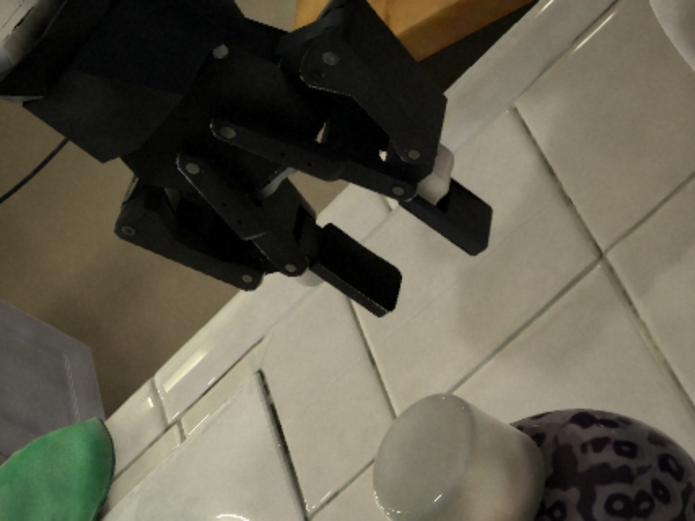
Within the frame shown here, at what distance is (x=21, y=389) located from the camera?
2.278 meters

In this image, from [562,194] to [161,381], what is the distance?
0.803 feet

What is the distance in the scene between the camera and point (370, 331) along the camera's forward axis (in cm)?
72.0

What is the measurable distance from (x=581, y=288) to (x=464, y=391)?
0.211 ft

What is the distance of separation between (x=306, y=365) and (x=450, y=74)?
18.64 inches

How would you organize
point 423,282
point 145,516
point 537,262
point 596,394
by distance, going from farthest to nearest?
point 145,516 > point 423,282 > point 537,262 > point 596,394

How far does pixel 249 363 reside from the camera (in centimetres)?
77.2

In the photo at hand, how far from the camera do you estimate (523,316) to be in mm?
656

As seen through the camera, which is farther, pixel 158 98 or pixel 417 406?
pixel 158 98

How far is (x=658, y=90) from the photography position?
2.167 ft

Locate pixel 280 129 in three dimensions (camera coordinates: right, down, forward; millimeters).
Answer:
(-23, -44, 554)

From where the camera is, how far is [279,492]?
0.710 meters

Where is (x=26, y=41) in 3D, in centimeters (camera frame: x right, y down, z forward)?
(-10.2, -7.0, 52.3)

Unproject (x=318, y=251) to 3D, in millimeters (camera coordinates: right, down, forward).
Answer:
(-11, -3, 610)

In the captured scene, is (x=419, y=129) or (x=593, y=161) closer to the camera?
(x=419, y=129)

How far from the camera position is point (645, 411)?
0.588m

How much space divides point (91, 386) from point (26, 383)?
5.87 inches

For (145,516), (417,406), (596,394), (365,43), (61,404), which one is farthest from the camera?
(61,404)

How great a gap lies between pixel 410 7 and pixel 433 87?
23.00 inches

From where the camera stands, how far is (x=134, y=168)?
587 mm

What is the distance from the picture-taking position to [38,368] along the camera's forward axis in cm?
235.2

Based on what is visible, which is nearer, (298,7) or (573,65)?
(573,65)

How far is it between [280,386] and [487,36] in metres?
0.457
